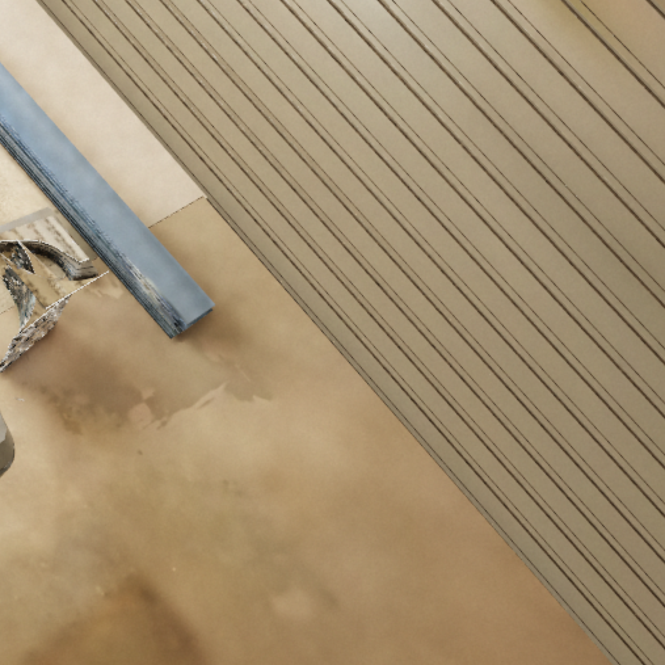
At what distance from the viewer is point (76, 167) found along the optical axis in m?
2.112

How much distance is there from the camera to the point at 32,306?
72.69 inches

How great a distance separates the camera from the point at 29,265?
185.4 centimetres

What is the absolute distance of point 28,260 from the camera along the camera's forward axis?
1857mm

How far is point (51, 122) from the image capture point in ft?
7.011

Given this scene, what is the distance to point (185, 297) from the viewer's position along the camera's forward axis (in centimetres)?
208.8
